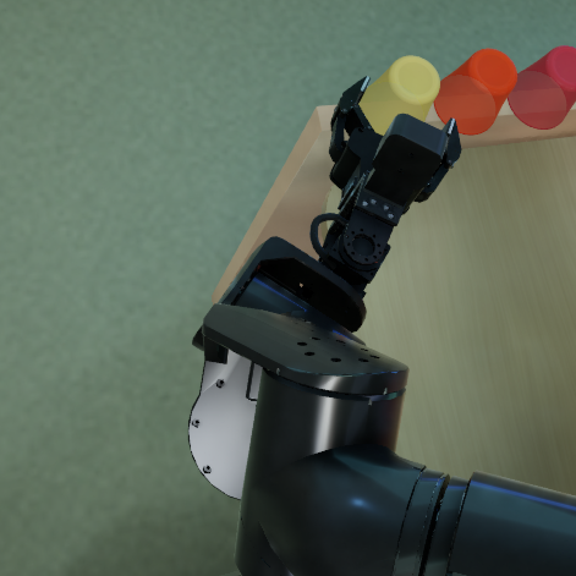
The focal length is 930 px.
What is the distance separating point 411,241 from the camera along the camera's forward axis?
1036 mm

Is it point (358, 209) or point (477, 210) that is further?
point (477, 210)

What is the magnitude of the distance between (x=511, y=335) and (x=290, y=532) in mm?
630

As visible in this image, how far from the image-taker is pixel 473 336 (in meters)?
1.02

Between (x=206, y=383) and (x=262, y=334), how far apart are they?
7.5 cm

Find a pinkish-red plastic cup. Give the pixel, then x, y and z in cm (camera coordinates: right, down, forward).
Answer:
(558, 82), at (28.9, -21.9, 96.6)

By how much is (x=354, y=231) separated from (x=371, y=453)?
33.1 cm

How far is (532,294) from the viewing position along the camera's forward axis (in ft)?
3.45

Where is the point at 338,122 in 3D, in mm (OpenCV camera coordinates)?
(47, -156, 868)

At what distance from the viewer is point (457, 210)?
1.06 m

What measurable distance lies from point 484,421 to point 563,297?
176 mm

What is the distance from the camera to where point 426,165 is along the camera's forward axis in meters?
0.74

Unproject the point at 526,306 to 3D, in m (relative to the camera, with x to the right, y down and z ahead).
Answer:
(0.268, 0.020, 1.046)

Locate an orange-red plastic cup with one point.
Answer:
(492, 84)

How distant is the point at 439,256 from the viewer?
1039 mm

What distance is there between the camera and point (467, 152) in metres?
1.08

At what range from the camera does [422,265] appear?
103.1cm

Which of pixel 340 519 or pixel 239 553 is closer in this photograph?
pixel 340 519

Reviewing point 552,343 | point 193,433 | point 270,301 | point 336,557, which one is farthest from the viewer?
point 552,343
